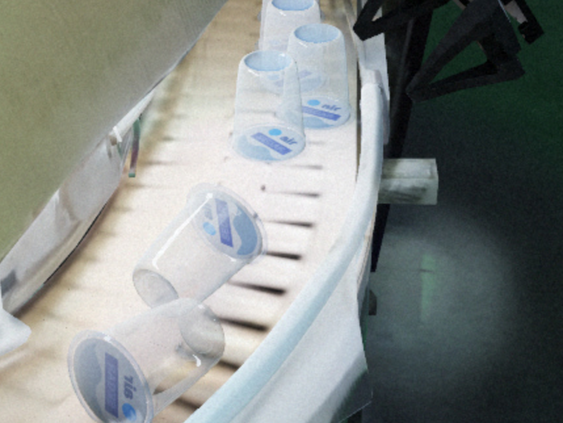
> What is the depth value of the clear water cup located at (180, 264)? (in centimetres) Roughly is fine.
76 centimeters
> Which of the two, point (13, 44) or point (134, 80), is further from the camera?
Point (134, 80)
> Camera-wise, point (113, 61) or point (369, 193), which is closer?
Point (113, 61)
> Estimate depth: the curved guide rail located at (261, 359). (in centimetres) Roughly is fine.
66 centimeters
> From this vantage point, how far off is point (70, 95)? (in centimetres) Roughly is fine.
66 centimeters
